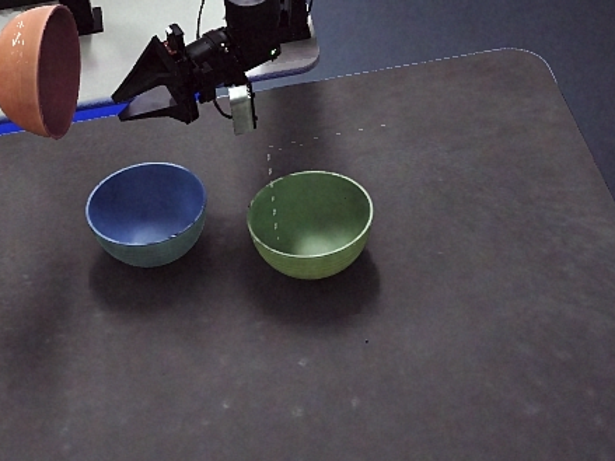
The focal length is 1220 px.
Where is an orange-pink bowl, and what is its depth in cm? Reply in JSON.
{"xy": [21, 87], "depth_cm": 130.7}
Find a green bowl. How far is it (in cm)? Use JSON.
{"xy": [328, 250], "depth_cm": 147.6}
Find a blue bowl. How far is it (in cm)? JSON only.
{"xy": [125, 205], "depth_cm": 153.8}
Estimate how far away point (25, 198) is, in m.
1.616
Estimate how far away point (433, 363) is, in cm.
134.2
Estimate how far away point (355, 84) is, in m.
1.688
